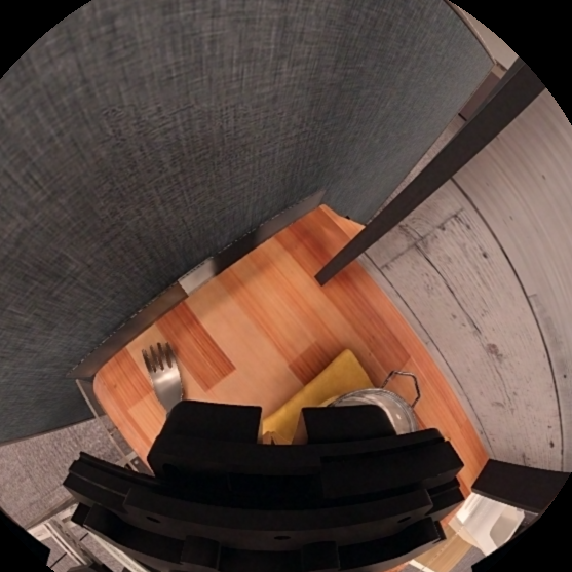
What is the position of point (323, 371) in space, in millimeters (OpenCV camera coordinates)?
(29, 63, 170)

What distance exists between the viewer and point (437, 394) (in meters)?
0.19

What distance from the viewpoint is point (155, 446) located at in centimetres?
3.1

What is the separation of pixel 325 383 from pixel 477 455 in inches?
9.73

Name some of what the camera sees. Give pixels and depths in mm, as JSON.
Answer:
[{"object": "utensil", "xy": [164, 387], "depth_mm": 147}]

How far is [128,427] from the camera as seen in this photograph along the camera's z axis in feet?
0.43

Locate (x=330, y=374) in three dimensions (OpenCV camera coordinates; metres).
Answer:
(0.033, 0.065, 0.168)

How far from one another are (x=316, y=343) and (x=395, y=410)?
0.270 feet

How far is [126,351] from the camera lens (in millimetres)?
151

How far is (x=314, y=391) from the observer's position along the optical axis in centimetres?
16.2

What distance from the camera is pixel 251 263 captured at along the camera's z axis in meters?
0.19

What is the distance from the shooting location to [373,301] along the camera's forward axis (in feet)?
0.67

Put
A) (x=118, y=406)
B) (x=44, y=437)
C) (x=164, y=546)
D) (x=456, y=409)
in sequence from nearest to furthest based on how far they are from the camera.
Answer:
(x=164, y=546)
(x=118, y=406)
(x=456, y=409)
(x=44, y=437)

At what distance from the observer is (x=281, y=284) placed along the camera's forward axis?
19.2 centimetres

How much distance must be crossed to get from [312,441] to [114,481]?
0.130 ft

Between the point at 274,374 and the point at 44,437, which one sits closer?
the point at 274,374

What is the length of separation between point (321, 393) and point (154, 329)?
135 mm

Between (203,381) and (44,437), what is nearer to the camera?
(203,381)
